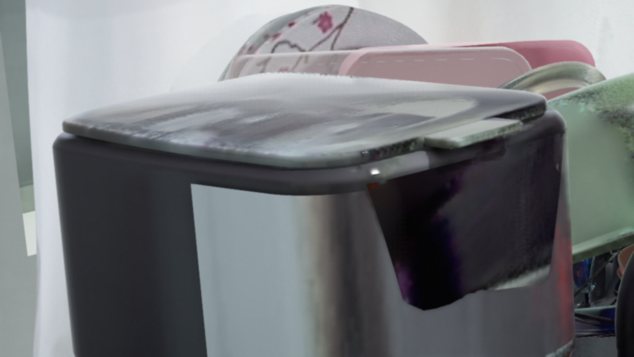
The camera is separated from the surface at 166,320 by 772 mm.
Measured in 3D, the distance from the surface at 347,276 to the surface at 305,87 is 168 mm.
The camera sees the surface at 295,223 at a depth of 696 mm.
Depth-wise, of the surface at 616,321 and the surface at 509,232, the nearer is the surface at 509,232.
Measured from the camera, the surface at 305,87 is 838 mm away.
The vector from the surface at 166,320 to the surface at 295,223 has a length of 110 mm.
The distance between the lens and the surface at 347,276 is 697 mm.
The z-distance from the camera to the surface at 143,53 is 1121 mm.
